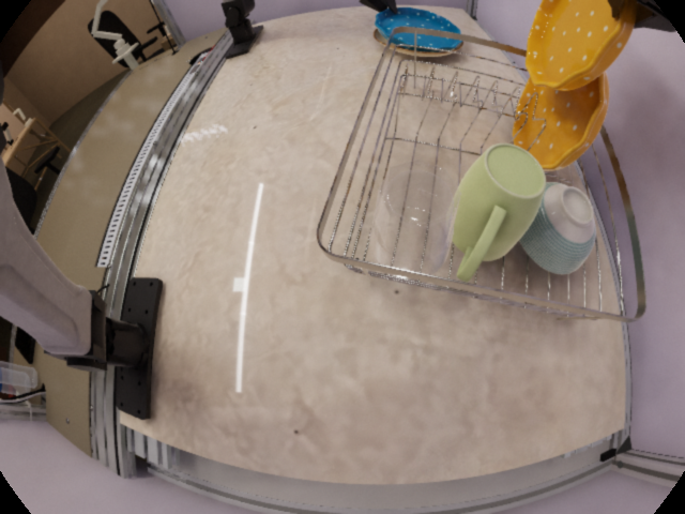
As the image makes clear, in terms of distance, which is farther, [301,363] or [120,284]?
[120,284]

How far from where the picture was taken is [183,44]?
28.19 inches

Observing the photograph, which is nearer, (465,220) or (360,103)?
(465,220)

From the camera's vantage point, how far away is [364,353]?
274 millimetres

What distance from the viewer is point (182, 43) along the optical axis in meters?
0.710

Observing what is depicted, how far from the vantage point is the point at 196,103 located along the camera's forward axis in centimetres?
50.0

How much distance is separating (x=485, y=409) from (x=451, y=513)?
0.560ft

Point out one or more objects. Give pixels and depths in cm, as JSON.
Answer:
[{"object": "light green mug", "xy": [493, 183], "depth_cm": 18.2}, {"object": "metal wire dish rack", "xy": [605, 316], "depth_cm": 15.0}, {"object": "clear cup", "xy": [413, 206], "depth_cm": 19.5}]

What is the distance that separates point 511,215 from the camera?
18.9cm

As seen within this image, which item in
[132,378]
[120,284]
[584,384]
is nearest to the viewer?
[584,384]

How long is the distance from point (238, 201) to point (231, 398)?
259 millimetres

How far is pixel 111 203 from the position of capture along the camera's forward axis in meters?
0.420

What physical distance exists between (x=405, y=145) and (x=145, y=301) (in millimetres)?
429

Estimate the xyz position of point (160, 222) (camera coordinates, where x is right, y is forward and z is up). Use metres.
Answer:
(-0.294, 0.380, 0.056)

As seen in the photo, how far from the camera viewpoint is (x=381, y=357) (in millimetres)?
270

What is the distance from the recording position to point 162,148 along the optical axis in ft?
1.503

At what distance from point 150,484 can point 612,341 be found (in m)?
0.681

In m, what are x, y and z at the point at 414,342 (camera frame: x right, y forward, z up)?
(0.074, 0.271, -0.088)
